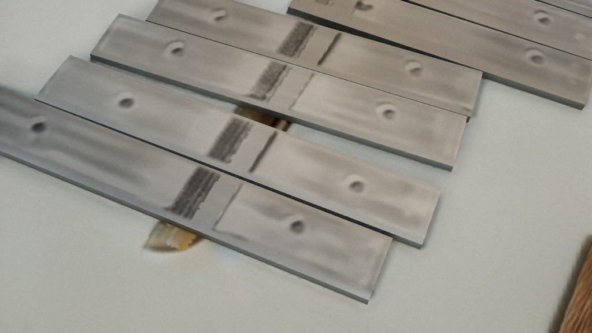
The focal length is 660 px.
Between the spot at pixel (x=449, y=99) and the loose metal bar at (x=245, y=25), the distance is 118 millimetres.
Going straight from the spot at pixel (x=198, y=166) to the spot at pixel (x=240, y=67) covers 65 millimetres.
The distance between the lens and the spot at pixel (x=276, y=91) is 344 millimetres.
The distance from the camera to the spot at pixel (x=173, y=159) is 319 millimetres.
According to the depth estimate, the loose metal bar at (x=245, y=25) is 368 millimetres from the camera.
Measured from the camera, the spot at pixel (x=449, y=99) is 344 millimetres away.
